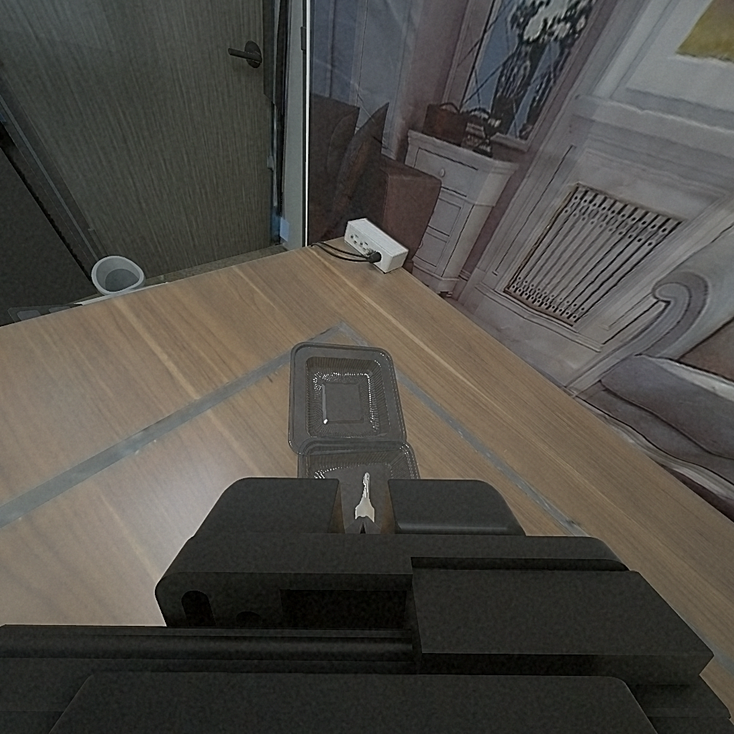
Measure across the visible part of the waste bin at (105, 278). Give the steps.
Real size ≈ 16.4 cm
Edges: (113, 255), (121, 291)
Size in the image = √((121 - 113)² + (291 - 255)²) = 37 px
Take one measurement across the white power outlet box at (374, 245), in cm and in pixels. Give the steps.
Real size ≈ 15.6 cm
Edges: (347, 224), (402, 266)
Size in the image = √((402 - 347)² + (266 - 224)²) = 69 px
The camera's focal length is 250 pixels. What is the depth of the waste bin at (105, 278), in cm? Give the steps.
Distance from the camera = focal length × real size / size in the image = 250 × 16.4 / 37 = 110.8 cm
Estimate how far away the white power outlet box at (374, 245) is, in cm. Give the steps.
Distance from the camera = focal length × real size / size in the image = 250 × 15.6 / 69 = 56.5 cm
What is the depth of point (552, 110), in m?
0.352
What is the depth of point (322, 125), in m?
0.565
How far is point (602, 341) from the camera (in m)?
0.460
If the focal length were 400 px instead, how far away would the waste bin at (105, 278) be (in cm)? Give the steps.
Distance from the camera = focal length × real size / size in the image = 400 × 16.4 / 37 = 177.3 cm
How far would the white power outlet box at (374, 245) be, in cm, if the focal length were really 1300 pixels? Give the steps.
Distance from the camera = focal length × real size / size in the image = 1300 × 15.6 / 69 = 293.9 cm
